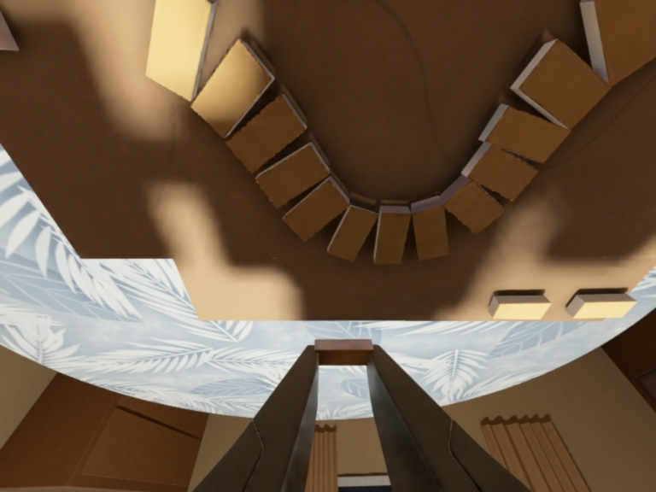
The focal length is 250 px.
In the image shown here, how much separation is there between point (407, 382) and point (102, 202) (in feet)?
0.345

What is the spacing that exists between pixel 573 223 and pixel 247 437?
113 millimetres

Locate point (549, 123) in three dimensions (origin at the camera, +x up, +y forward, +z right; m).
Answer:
(0.030, 0.060, 0.054)

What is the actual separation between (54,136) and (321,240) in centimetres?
7.9

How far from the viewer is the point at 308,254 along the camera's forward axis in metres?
0.089

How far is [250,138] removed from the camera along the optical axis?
0.203 feet

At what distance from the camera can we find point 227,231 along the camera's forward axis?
0.084 metres

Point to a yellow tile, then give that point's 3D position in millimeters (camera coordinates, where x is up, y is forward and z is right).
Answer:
[217,102], at (33, 57, -26)

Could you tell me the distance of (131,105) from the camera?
0.063 m

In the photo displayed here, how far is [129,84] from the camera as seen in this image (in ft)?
0.198

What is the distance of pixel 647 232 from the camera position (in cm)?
8.4

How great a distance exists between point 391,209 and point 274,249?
4.2cm

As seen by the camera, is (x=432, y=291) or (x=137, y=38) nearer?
(x=137, y=38)

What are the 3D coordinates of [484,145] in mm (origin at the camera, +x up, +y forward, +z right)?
(27, 66, 42)

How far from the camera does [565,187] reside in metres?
0.075

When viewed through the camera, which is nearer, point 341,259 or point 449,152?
point 449,152

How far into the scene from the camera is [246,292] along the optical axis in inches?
3.91

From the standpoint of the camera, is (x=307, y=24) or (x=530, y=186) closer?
(x=307, y=24)
